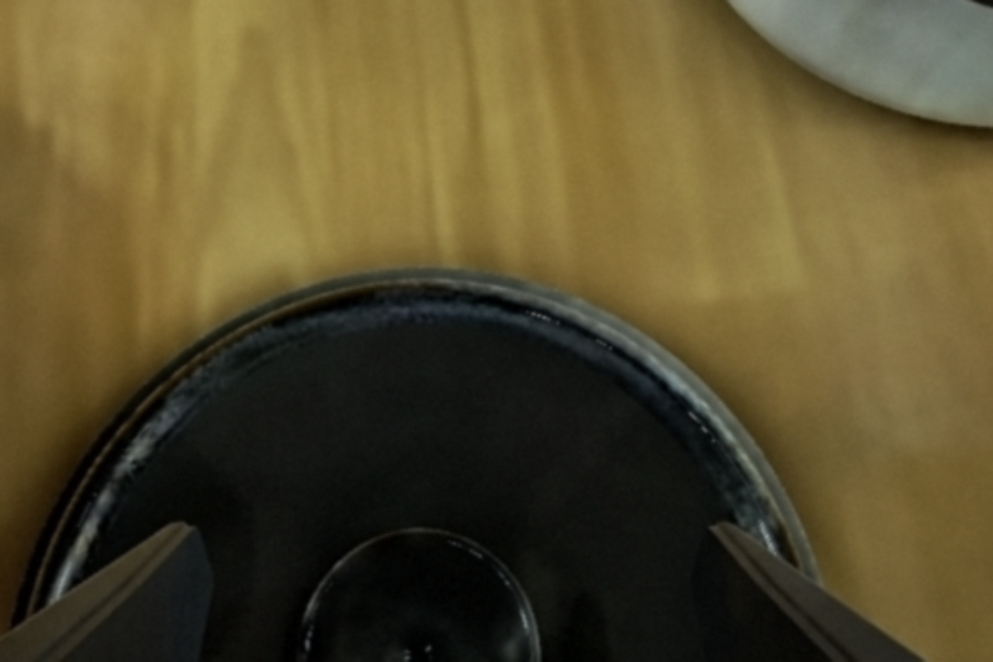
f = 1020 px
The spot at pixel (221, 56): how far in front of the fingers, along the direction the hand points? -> 4.4in
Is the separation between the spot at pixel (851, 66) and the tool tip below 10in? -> yes
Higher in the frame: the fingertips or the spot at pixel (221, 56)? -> the spot at pixel (221, 56)
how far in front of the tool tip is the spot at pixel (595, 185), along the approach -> 3.4in
